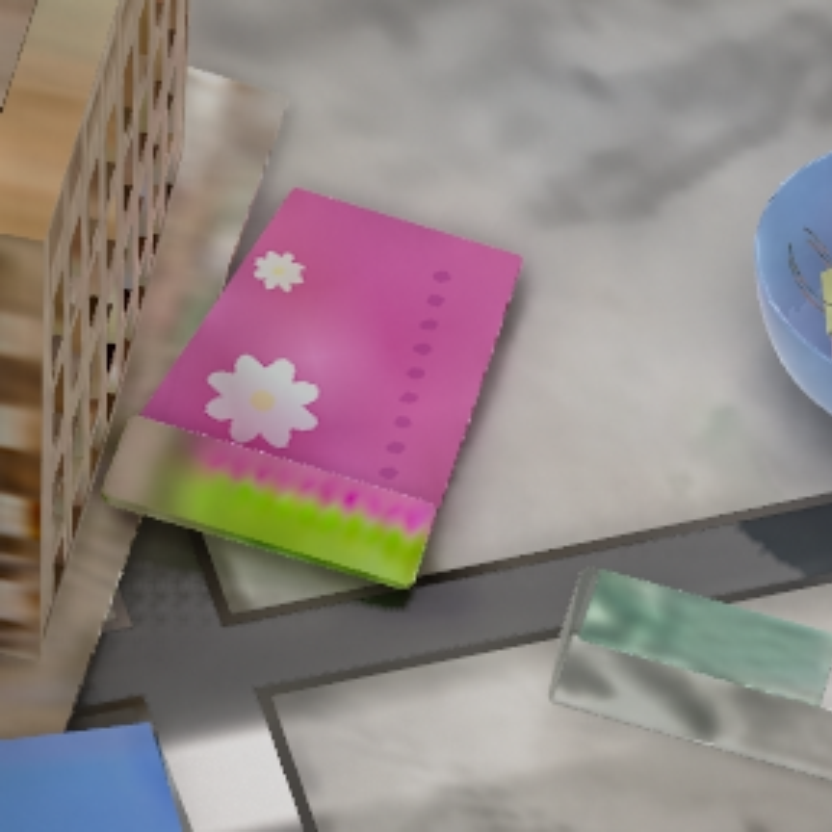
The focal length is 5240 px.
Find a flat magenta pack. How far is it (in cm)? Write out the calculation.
Location: (299, 382)
Edges: (191, 338), (464, 431)
Apparent span = sqrt((464 - 191)^2 + (431 - 338)^2) = 288 px
Physical span: about 12.8 cm
Distance = focal length * physical span / apparent span = 5240 * 12.8 / 288 = 232.9 cm
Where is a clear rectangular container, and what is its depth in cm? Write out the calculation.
Location: (634, 634)
Edges: (710, 747), (749, 610)
Apparent span = sqrt((749 - 710)^2 + (747 - 610)^2) = 142 px
Physical span: about 6.2 cm
Distance = focal length * physical span / apparent span = 5240 * 6.2 / 142 = 228.8 cm
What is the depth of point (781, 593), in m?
2.29
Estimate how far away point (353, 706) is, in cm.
221.8
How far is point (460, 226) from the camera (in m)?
2.40
